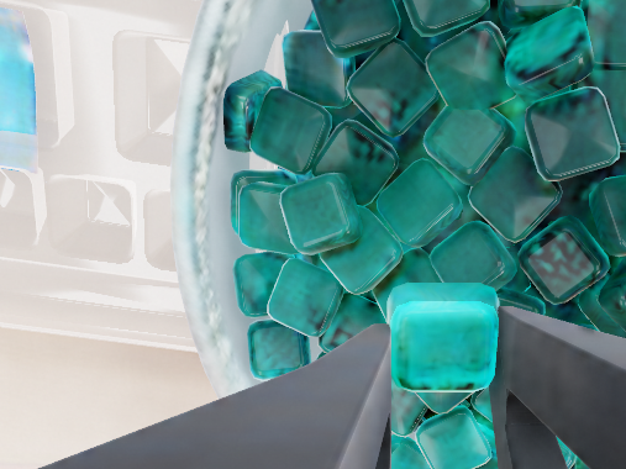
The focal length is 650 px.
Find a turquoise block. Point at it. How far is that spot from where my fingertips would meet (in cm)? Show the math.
Where the fingertips would meet: pixel (440, 353), depth ≈ 10.0 cm
Turquoise block: pixel (451, 336), depth ≈ 9.1 cm
Forward = object depth - fingertip depth = 9.1 - 10.0 = -0.9 cm
Right of the fingertips ≈ 0.1 cm
Down from the fingertips ≈ -0.3 cm
Distance = sqrt(forward^2 + right^2 + down^2) = sqrt((-0.9)^2 + 0.1^2 + (-0.3)^2) = 1.0 cm
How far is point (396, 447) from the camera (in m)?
0.183
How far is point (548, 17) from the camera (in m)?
0.126
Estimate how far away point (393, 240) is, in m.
0.146
